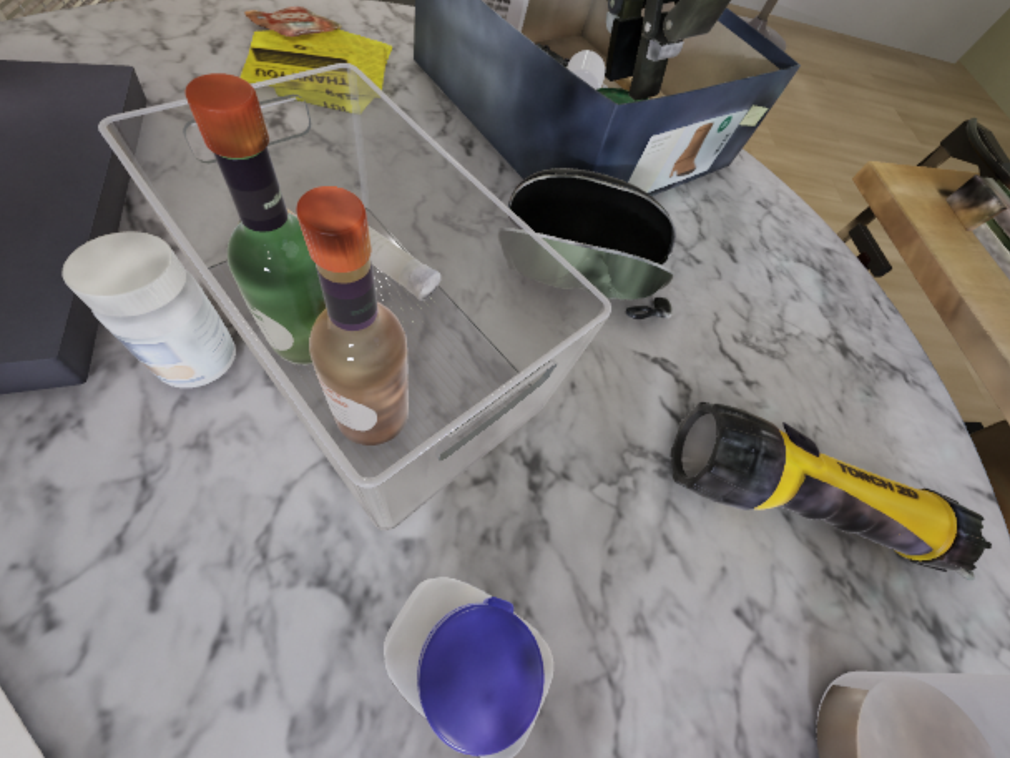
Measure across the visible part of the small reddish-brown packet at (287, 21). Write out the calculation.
Real span ≈ 9.1 cm
Edges: (251, 21), (333, 21)
Span in the image = 333 − 251 = 82 px
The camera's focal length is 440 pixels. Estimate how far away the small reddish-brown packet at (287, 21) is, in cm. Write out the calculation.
Distance = focal length × real span ÷ span in the image = 440 × 9.1 ÷ 82 = 48.8 cm
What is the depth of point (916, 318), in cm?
157.2
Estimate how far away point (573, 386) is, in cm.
35.0
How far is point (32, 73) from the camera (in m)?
0.37
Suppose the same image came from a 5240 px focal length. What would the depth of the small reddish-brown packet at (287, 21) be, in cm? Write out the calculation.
Distance = focal length × real span ÷ span in the image = 5240 × 9.1 ÷ 82 = 581.5 cm
